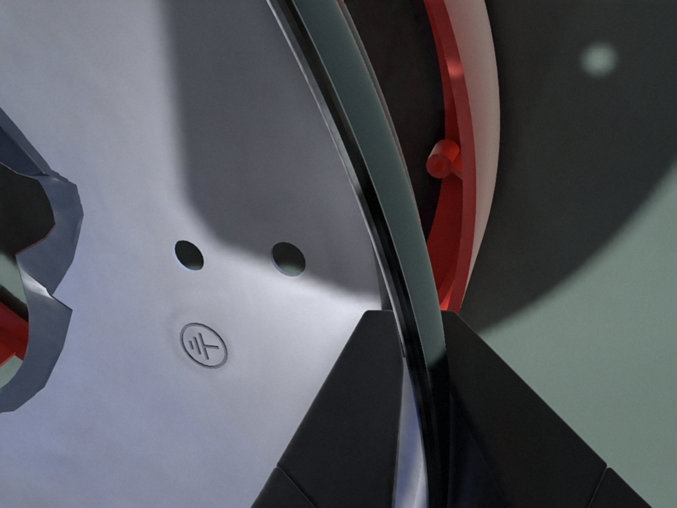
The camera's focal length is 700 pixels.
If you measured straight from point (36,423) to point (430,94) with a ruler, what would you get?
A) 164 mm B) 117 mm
B
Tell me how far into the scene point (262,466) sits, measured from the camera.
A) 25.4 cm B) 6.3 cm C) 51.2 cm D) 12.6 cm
D
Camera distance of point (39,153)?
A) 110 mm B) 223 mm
A
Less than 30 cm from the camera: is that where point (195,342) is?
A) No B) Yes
B
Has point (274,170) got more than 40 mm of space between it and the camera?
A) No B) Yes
B
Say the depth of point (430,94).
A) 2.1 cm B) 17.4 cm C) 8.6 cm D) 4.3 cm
B
